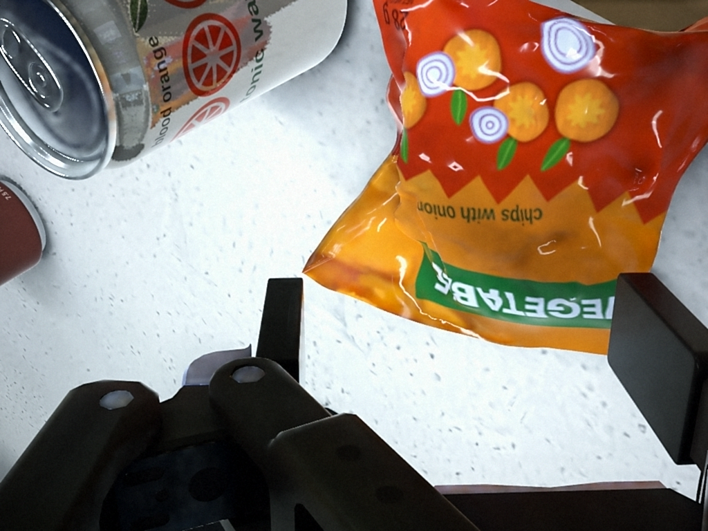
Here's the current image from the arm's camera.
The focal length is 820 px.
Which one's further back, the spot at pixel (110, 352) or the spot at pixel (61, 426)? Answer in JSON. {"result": "spot at pixel (110, 352)"}
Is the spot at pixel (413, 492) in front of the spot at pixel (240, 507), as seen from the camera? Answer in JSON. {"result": true}
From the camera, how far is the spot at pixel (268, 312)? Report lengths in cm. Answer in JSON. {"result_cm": 14.7}
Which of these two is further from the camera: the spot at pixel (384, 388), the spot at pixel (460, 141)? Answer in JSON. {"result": "spot at pixel (384, 388)"}
